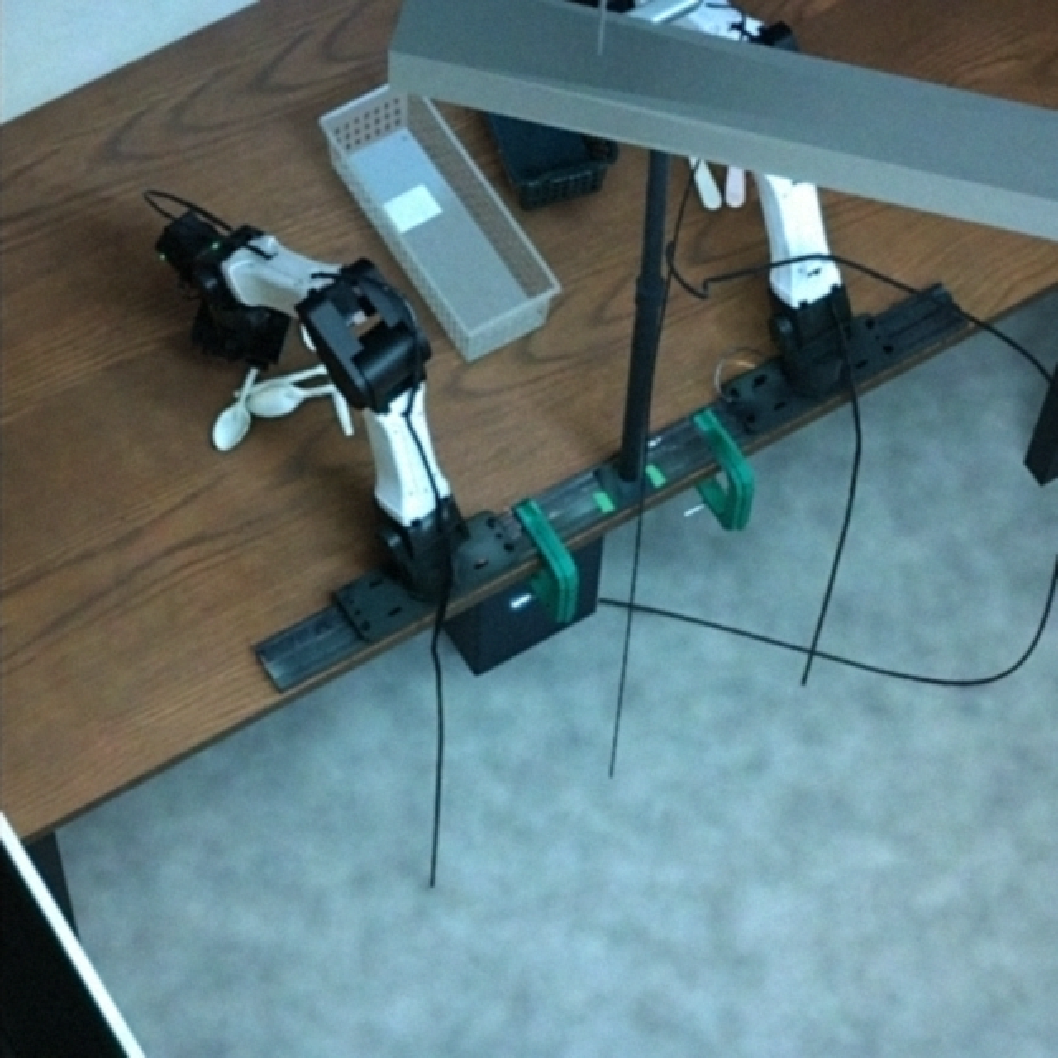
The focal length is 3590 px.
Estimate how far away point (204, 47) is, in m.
4.27
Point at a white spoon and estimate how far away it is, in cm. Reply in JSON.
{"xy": [286, 400], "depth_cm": 404.5}
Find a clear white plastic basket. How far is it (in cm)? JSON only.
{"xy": [390, 174], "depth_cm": 419.6}
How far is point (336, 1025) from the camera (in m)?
4.51
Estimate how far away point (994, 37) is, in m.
4.31
